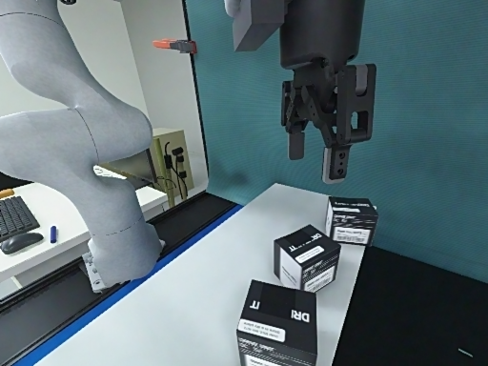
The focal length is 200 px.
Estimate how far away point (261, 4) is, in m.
0.142
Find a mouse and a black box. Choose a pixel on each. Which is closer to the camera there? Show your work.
Mouse: pixel (31, 238), depth ≈ 65.6 cm
Black box: pixel (357, 221), depth ≈ 27.5 cm
Comparison: 27.5 < 65.6
Closer to the camera: black box
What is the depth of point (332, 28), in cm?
16.4
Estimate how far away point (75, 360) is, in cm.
18.3
